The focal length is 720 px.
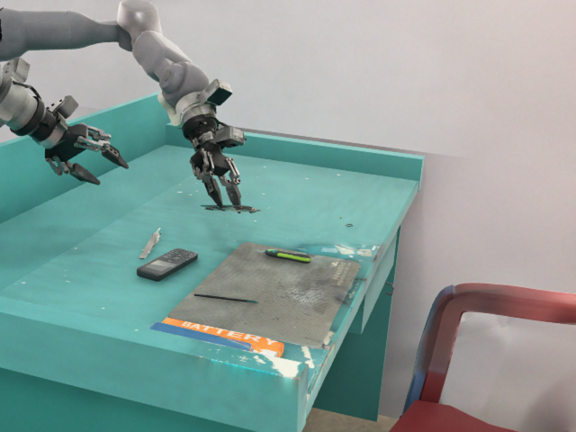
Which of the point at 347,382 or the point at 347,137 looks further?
the point at 347,382

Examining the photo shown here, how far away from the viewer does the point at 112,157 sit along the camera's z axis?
1.239 meters

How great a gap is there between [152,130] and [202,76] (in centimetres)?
67.4

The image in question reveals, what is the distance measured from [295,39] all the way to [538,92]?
2.180 ft

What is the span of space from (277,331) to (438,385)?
1.913ft

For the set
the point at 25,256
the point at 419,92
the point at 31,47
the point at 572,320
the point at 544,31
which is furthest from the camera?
the point at 419,92

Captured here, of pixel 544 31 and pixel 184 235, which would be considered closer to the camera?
pixel 184 235

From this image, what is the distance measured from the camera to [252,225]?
156.3 centimetres

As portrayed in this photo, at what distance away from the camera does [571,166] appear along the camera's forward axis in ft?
6.143

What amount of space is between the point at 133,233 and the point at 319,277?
16.28 inches

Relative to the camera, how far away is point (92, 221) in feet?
5.008

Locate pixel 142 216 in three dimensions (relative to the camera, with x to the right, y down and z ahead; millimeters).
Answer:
(-320, 1, 1575)

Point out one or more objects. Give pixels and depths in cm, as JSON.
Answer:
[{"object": "black keypad phone", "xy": [166, 265], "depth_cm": 129.8}]

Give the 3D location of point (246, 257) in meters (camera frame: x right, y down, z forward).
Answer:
(-0.081, 0.081, 1.392)

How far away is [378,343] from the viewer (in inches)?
85.12

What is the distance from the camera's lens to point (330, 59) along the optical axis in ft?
6.491

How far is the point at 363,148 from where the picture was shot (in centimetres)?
201.4

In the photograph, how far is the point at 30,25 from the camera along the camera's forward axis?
159.0 centimetres
